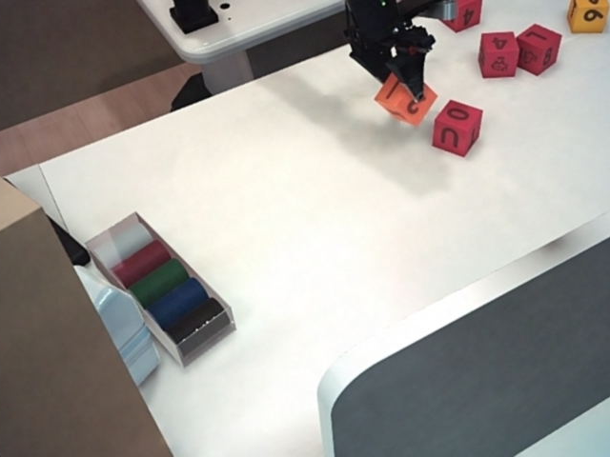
depth from camera for the orange letter block at (394, 100)
[A] 3.589 m
[B] 7.125 m
[C] 1.808 m
[D] 0.911 m
[D] 0.911 m
Find the depth of the surface at (451, 232).
[A] 0.302 m
[B] 0.520 m
[C] 0.895 m
[C] 0.895 m
If I'm looking through this camera, how far away is the red letter block at (495, 51)?
[A] 1.838 m
[B] 0.351 m
[C] 1.059 m
[D] 0.609 m
[C] 1.059 m
Depth comparison between the surface at (132, 145) and the surface at (179, 439): which is farther?
[A] the surface at (132, 145)
[B] the surface at (179, 439)
[A] the surface at (132, 145)
the surface at (225, 395) or the surface at (505, 1) nearer to camera
[A] the surface at (225, 395)
[B] the surface at (505, 1)
[A] the surface at (225, 395)
What depth would a depth sensor at the camera report for the surface at (408, 236)?
[A] 1.602 m
[B] 0.895 m
[B] 0.895 m
At what distance from the camera does the surface at (372, 154) appear?
[A] 2.127 m
[B] 1.000 m
[B] 1.000 m
